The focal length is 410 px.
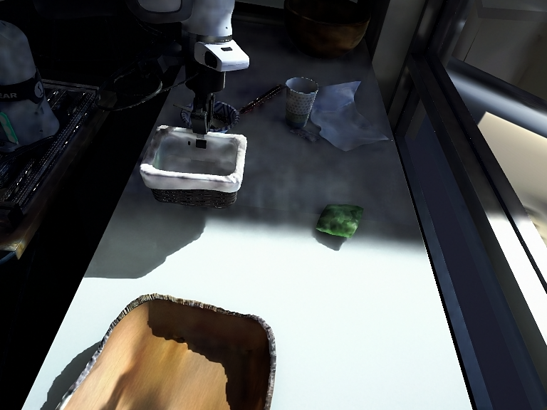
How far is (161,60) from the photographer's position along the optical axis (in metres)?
0.697

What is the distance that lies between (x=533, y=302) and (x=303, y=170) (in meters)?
0.540

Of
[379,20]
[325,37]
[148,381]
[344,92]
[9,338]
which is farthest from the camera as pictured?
[379,20]

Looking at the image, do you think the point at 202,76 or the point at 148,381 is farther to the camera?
the point at 202,76

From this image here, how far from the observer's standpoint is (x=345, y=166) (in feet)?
3.377

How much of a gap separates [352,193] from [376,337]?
1.197 feet

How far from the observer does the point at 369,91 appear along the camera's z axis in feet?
4.392

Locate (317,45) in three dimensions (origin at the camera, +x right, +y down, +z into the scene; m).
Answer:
(0.148, -0.540, 1.382)

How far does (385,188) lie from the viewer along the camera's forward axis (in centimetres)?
98.7

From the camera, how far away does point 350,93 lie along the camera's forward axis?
118.3cm

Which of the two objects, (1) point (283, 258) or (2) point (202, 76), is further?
(1) point (283, 258)

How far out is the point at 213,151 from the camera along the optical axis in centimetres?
85.3

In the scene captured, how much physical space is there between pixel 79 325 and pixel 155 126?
56.9 cm

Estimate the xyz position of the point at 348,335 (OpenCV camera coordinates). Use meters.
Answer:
(0.127, 0.221, 0.691)

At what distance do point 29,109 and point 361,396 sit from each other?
866 mm

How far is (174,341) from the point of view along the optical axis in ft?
2.067

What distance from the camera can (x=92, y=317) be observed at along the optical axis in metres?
0.660
